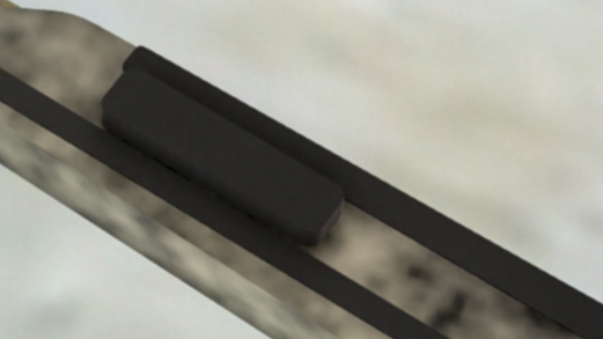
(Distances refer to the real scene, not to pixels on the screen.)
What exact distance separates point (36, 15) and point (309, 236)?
5.0cm

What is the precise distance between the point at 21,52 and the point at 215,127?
29mm

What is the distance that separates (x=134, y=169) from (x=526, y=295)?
2.10 inches

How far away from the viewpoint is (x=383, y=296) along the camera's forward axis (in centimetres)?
43.9

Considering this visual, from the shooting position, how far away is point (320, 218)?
0.439m

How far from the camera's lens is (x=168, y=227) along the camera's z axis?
0.442 meters

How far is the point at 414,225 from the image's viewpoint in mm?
444

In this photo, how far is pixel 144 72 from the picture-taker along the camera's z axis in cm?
44.9

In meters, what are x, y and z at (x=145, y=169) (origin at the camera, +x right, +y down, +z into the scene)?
(-0.020, 0.000, 0.445)

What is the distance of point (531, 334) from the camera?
43.7 cm

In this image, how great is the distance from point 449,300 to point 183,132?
0.041 meters

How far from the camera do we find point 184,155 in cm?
44.3

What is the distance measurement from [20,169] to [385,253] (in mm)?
51

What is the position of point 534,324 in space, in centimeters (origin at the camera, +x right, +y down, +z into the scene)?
(3.0, 2.0, 43.8)

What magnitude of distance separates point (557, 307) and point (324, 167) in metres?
0.036

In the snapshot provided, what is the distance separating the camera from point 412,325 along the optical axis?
436mm

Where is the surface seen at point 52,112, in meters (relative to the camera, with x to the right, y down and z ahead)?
(-0.033, -0.007, 0.449)

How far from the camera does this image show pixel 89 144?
0.447m
